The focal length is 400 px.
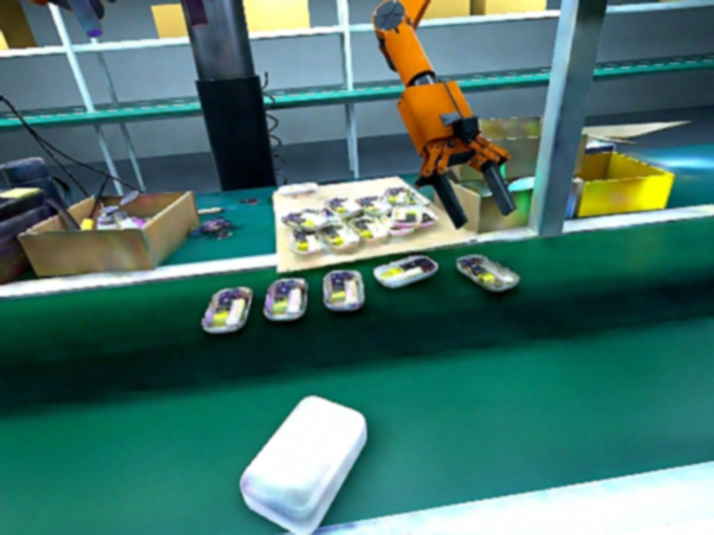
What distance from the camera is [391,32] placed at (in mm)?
552

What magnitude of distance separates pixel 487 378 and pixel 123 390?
35.8 cm

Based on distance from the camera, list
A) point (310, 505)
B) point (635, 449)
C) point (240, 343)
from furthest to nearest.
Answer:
1. point (240, 343)
2. point (635, 449)
3. point (310, 505)

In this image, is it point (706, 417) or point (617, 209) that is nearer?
point (706, 417)

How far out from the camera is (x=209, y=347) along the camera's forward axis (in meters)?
0.448

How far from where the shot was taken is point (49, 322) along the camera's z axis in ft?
1.691

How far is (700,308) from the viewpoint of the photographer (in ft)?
1.477

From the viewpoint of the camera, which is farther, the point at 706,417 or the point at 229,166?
the point at 229,166

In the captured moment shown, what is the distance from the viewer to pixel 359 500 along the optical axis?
285mm

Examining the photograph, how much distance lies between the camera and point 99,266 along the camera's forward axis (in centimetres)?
61.4

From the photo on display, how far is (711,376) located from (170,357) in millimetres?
532

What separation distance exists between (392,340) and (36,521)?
325 millimetres

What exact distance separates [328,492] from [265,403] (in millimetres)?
122

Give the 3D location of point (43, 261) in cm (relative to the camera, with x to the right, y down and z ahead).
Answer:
(-47.9, -1.0, 61.0)

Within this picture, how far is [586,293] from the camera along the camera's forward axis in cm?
49.2

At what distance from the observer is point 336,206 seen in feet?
2.378

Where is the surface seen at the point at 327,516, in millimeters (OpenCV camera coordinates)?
(-21, 173, 277)
